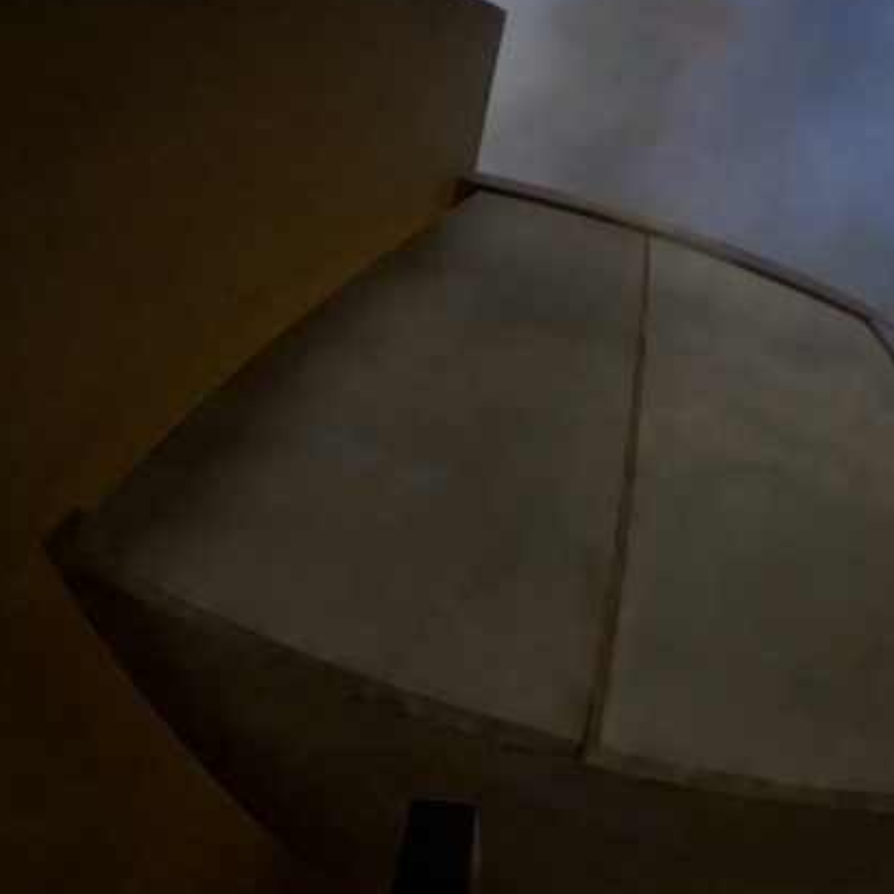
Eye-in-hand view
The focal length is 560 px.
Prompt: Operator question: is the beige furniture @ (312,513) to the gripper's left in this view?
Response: Yes

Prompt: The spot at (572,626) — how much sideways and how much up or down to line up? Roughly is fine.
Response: Right: 3 cm and up: 2 cm

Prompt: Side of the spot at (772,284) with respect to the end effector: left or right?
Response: Right

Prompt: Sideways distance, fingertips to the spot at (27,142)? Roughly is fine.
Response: Left: 10 cm

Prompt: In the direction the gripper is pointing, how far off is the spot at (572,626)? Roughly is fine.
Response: Approx. 4 cm

